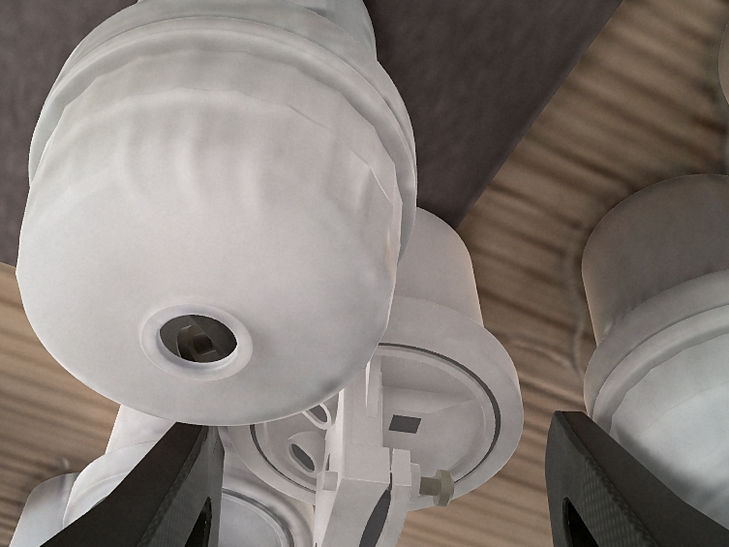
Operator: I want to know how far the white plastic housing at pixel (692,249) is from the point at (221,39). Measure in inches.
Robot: 4 in
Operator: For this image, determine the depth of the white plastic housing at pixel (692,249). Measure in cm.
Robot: 15 cm
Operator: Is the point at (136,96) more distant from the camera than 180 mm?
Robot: no
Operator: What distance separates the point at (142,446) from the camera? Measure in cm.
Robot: 17 cm
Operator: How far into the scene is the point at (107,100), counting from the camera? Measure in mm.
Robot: 96 mm
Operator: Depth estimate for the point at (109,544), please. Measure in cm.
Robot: 10 cm
